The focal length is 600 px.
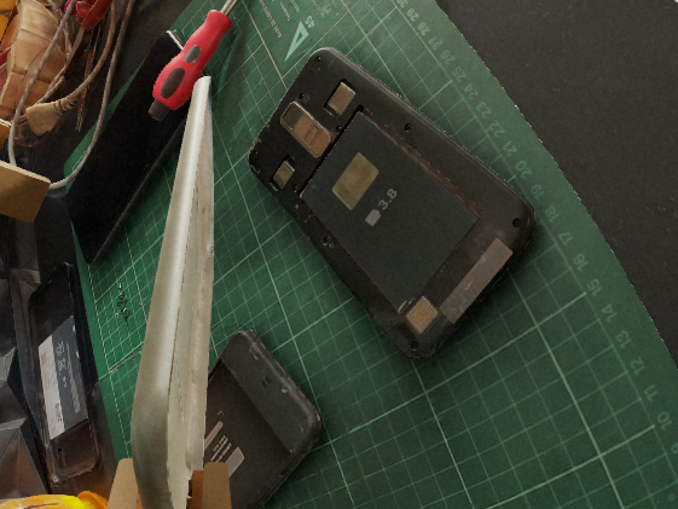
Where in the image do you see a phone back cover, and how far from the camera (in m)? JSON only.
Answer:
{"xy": [158, 399], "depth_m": 0.074}

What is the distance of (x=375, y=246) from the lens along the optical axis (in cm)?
23.6

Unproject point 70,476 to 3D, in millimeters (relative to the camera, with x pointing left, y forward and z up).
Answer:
(179, 367, -160)

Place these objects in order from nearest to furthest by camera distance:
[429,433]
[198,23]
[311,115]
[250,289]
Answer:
[429,433] → [311,115] → [250,289] → [198,23]

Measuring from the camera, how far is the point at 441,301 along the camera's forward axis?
21.5cm

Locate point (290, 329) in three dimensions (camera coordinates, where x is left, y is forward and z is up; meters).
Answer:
(0.021, 0.268, -0.034)

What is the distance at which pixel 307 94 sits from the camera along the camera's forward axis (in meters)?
0.271

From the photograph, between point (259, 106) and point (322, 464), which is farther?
point (259, 106)

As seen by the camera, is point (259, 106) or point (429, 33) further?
point (259, 106)

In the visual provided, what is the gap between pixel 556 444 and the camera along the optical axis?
189 millimetres

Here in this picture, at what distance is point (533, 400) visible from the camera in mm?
197

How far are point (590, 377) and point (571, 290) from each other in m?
0.030

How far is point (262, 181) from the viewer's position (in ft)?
0.922

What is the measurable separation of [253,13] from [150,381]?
11.28 inches

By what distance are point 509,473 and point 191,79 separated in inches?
9.92

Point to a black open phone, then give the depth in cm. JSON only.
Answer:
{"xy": [446, 296], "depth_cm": 21.4}

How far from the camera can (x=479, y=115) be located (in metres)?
0.224

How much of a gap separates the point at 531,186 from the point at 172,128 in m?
0.215

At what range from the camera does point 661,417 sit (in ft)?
0.553
